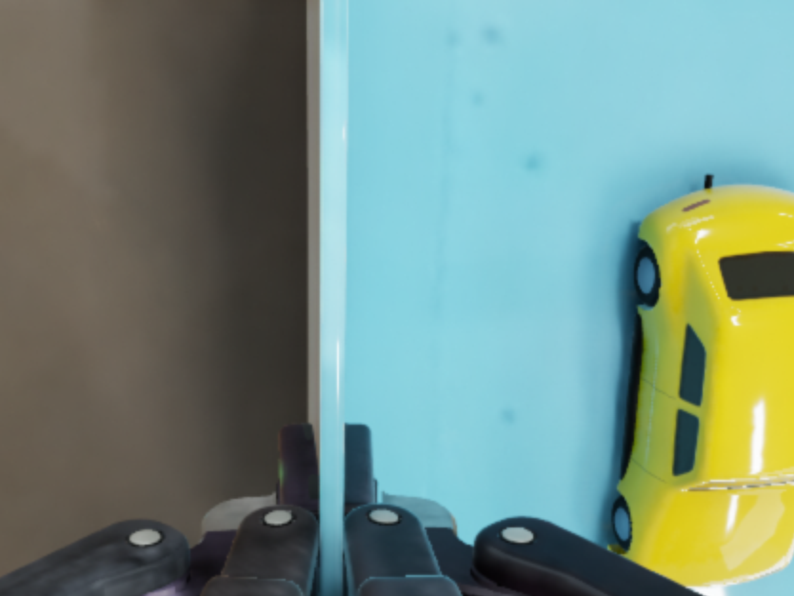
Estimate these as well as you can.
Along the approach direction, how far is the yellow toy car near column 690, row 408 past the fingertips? Along the tool axis, the yellow toy car near column 690, row 408 sits beyond the tool tip by 3.5 centimeters.
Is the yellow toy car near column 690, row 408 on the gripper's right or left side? Horizontally, the yellow toy car near column 690, row 408 is offset from the gripper to the right.
